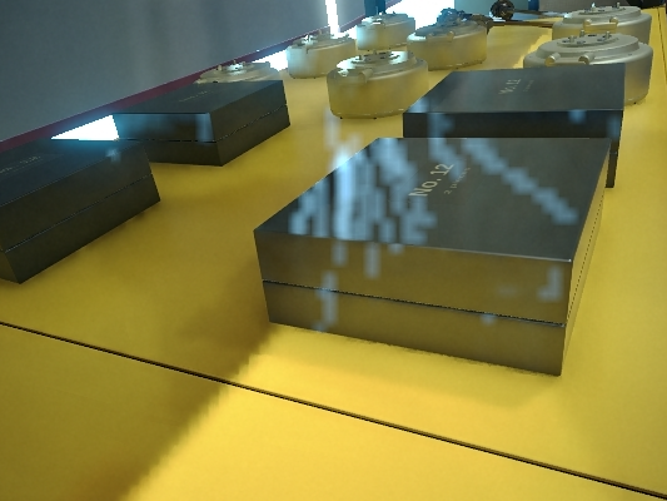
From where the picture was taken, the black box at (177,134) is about 43cm away.
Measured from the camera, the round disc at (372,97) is 48cm away.
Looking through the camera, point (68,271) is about 29cm away.
